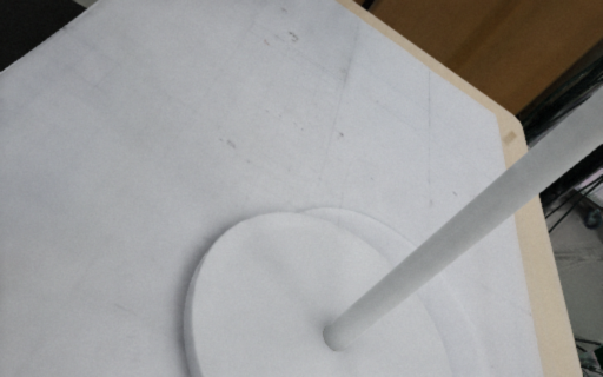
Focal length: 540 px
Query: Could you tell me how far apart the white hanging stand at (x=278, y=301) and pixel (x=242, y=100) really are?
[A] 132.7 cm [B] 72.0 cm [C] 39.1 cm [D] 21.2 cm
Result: D
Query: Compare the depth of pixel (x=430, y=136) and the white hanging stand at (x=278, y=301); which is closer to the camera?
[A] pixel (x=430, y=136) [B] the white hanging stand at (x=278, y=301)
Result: B
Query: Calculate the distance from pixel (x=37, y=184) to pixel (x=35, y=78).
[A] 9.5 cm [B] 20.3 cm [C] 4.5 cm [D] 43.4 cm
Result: A
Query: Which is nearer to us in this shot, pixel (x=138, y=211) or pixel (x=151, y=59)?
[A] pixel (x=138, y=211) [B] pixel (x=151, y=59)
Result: A
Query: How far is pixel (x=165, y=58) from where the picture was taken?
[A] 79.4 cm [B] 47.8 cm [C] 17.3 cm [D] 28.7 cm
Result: B
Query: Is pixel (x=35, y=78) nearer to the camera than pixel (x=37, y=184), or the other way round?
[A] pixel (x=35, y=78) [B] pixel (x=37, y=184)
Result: B
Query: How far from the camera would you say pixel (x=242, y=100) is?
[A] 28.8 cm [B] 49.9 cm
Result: B
